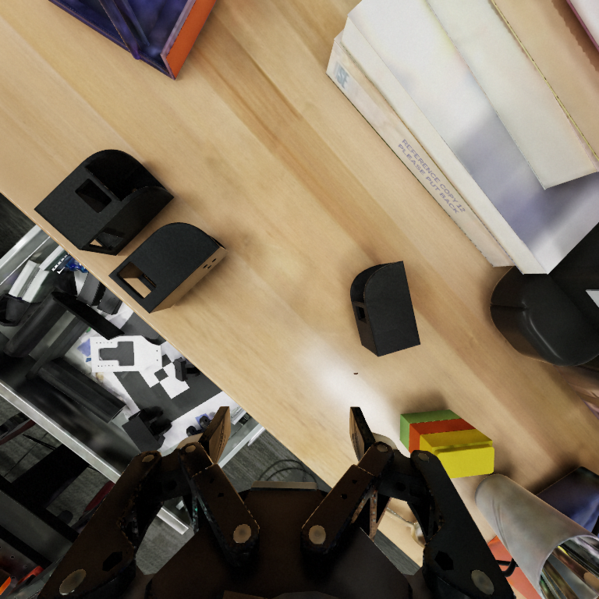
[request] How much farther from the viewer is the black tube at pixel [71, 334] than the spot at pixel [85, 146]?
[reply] about 0.203 meters
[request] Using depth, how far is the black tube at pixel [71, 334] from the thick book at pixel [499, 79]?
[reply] about 0.656 meters
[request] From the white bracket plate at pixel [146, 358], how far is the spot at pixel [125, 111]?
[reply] about 0.400 meters
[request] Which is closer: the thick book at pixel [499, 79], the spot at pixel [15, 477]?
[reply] the thick book at pixel [499, 79]
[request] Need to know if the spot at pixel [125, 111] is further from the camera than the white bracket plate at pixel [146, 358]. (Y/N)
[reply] N
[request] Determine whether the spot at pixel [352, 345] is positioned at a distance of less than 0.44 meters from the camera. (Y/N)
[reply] Y
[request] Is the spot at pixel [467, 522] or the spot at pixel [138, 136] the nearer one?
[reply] the spot at pixel [467, 522]
